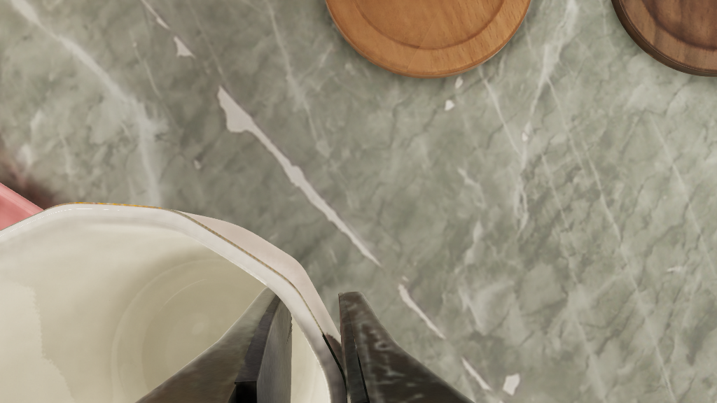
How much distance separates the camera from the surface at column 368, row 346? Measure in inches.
approximately 4.2in

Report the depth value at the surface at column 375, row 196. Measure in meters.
approximately 0.298m

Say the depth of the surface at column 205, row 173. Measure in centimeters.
approximately 29.7cm

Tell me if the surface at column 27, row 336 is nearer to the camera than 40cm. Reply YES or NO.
YES

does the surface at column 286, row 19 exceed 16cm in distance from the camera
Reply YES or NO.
YES

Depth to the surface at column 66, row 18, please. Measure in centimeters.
approximately 29.9cm

